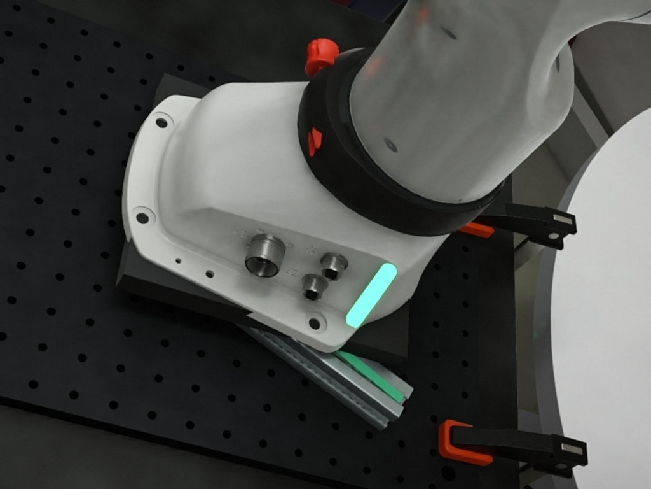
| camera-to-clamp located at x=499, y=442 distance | 0.78 meters |
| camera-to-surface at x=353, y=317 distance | 0.74 meters |
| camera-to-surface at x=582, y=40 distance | 2.16 meters |
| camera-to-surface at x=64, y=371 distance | 0.70 meters |
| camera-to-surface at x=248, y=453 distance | 0.72 meters |
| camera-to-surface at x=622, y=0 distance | 0.51 meters |
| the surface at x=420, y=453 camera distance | 0.78 meters |
